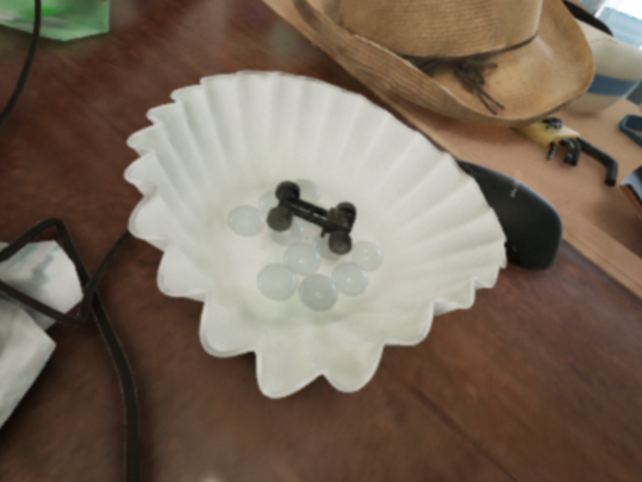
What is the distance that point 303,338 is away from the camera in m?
0.126

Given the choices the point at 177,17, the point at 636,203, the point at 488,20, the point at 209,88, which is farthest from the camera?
the point at 177,17

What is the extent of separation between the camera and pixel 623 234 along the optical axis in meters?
0.264

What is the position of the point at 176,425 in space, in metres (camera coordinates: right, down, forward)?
(-0.047, 0.060, 0.107)

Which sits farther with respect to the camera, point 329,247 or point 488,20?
point 488,20

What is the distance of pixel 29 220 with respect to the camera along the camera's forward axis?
141mm

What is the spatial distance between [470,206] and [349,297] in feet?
0.251

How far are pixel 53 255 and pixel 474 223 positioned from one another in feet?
0.585

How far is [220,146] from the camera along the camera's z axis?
158 mm

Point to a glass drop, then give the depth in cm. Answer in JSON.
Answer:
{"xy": [355, 284], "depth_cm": 14.8}

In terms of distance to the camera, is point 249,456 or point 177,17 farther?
point 177,17

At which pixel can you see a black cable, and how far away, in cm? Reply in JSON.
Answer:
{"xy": [130, 476], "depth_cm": 8.7}

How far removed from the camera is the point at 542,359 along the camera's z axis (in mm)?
166

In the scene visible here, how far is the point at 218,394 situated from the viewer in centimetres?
11.6

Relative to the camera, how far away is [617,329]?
19.6cm

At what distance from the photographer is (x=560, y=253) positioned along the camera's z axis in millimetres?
233

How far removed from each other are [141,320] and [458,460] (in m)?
0.131

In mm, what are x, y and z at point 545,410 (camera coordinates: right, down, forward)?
(102, 77, 147)

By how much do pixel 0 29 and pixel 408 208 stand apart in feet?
0.937
